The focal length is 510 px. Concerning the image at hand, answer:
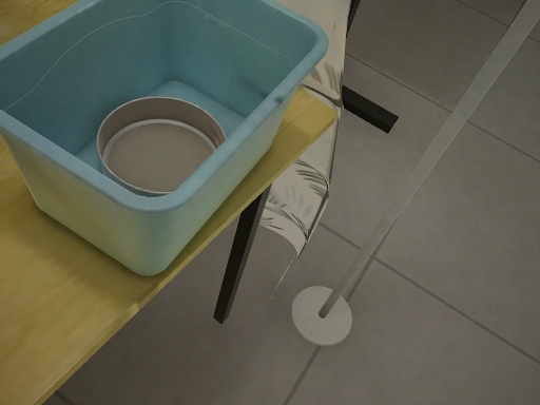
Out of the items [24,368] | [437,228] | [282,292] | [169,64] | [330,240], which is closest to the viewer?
[24,368]

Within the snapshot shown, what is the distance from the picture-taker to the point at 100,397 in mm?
1171

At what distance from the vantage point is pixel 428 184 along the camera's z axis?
175.9 cm

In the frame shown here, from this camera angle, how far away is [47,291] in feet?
1.72

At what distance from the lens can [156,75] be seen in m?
0.68

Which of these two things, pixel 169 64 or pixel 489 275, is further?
pixel 489 275

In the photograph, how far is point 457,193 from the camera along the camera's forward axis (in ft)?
5.77

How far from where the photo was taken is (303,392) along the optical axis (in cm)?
126.7

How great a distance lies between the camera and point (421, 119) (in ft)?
6.38

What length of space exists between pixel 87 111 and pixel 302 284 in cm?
96.1

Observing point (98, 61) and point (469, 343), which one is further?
point (469, 343)

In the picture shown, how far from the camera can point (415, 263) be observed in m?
1.56

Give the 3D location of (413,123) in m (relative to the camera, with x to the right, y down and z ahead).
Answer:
(0.539, -0.294, 1.923)

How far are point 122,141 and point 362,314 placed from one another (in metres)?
0.98

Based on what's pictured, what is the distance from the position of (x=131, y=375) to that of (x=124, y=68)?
838mm

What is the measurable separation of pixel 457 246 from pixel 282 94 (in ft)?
4.24

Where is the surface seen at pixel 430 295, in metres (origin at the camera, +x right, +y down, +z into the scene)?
(0.470, 0.273, 1.501)

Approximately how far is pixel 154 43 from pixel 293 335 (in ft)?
3.00

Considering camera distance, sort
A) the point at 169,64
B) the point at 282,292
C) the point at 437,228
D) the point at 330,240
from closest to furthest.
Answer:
the point at 169,64, the point at 282,292, the point at 330,240, the point at 437,228

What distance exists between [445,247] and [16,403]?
1.39m

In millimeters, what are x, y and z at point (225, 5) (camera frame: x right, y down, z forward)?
(-53, -233, 609)

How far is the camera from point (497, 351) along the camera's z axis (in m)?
1.44

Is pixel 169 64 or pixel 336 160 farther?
pixel 336 160
